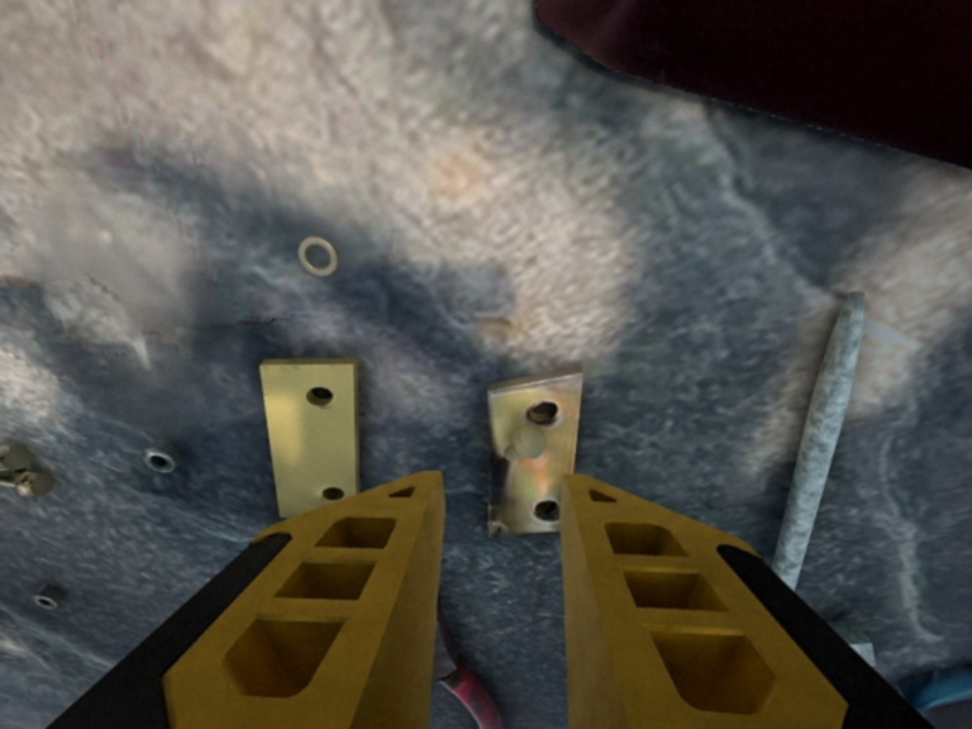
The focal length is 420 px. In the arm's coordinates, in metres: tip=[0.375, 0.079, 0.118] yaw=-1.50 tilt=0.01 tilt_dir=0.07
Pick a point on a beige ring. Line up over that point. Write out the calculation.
Beige ring: at (324, 241)
Going straight down, the gripper lands at: (504, 408)
Gap right in the image ≈ -0.044 m
Gap up in the image ≈ 0.047 m
Image right, in the arm's axes = (cos(yaw), sin(yaw)) = (cos(-1.50), sin(-1.50)) = (0.071, -0.997)
Image up, in the arm's axes = (-sin(yaw), cos(yaw)) = (0.997, 0.071)
Move = gap right * image right + gap up * image up = -0.044 * (0.071, -0.997) + 0.047 * (0.997, 0.071) = (0.044, 0.047) m
New position = tip + move = (0.375, 0.079) + (0.044, 0.047) = (0.419, 0.126) m
Length of the move = sqrt(0.044^2 + 0.047^2) = 0.064 m
Already lined up (within 0.02 m)? 0.064 >= 0.02, so no
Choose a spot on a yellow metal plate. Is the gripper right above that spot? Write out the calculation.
Yellow metal plate: at (328, 441)
Going straight down, the gripper lands at: (504, 408)
Gap right in the image ≈ -0.055 m
Gap up in the image ≈ -0.013 m
Image right, in the arm's axes = (cos(yaw), sin(yaw)) = (cos(-1.50), sin(-1.50)) = (0.071, -0.997)
Image up, in the arm's axes = (-sin(yaw), cos(yaw)) = (0.997, 0.071)
Move = gap right * image right + gap up * image up = -0.055 * (0.071, -0.997) + (-0.013) * (0.997, 0.071) = (-0.017, 0.054) m
New position = tip + move = (0.375, 0.079) + (-0.017, 0.054) = (0.358, 0.133) m
Length of the move = sqrt((-0.017)^2 + 0.054^2) = 0.057 m
Lined up (within 0.02 m)? 0.057 >= 0.02, so no
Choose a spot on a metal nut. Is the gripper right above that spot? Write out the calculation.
Metal nut: at (161, 452)
Going straight down, the gripper lands at: (504, 408)
Gap right in the image ≈ -0.112 m
Gap up in the image ≈ -0.020 m
Image right, in the arm's axes = (cos(yaw), sin(yaw)) = (cos(-1.50), sin(-1.50)) = (0.071, -0.997)
Image up, in the arm's axes = (-sin(yaw), cos(yaw)) = (0.997, 0.071)
Move = gap right * image right + gap up * image up = -0.112 * (0.071, -0.997) + (-0.020) * (0.997, 0.071) = (-0.028, 0.110) m
New position = tip + move = (0.375, 0.079) + (-0.028, 0.110) = (0.347, 0.189) m
Length of the move = sqrt((-0.028)^2 + 0.110^2) = 0.114 m
Lined up (within 0.02 m)? 0.114 >= 0.02, so no
